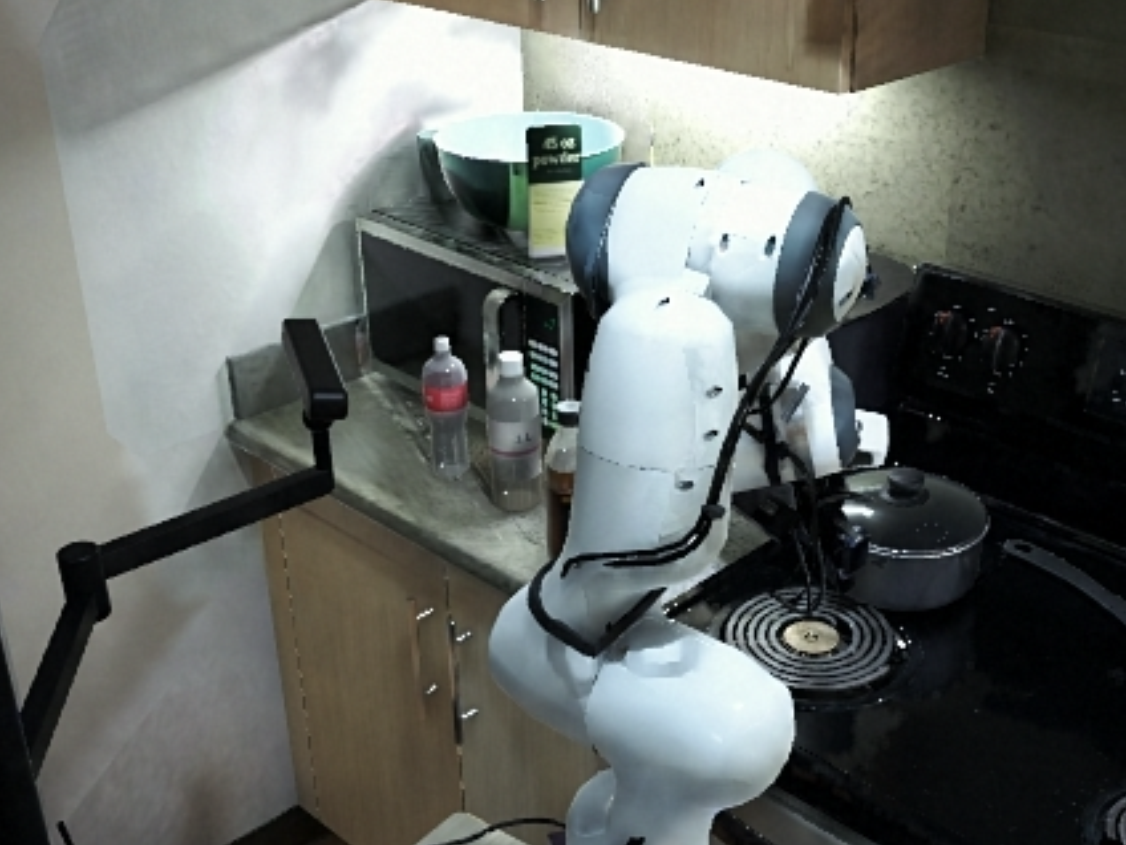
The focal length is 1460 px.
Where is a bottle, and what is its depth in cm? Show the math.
Pixel: (519, 413)
Opposite edges: (513, 351), (513, 512)
Apparent size = 512 - 351 = 161 px
Physical size: about 22.1 cm
Depth = focal length * physical size / apparent size = 1460 * 22.1 / 161 = 200.4 cm
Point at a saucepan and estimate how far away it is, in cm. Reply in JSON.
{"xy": [954, 580], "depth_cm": 162.1}
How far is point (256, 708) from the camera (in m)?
2.42
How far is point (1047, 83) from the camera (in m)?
1.78
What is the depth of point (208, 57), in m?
1.99
